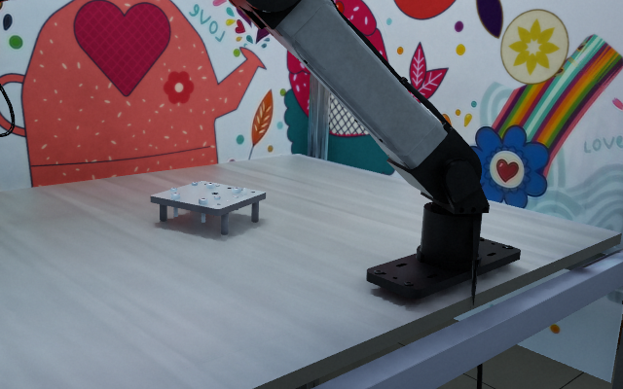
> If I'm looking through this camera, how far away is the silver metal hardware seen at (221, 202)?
The image puts the silver metal hardware seen at (221, 202) at a depth of 84cm.
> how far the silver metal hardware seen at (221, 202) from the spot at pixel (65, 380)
As the crow flies, the silver metal hardware seen at (221, 202) to the spot at pixel (65, 380) is 39cm.
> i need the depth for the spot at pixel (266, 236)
The spot at pixel (266, 236) has a depth from the camera of 84cm.
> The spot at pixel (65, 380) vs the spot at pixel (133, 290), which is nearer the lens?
In the depth comparison of the spot at pixel (65, 380) and the spot at pixel (133, 290), the closer one is the spot at pixel (65, 380).
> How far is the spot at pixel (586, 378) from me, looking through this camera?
The image puts the spot at pixel (586, 378) at a depth of 200cm.
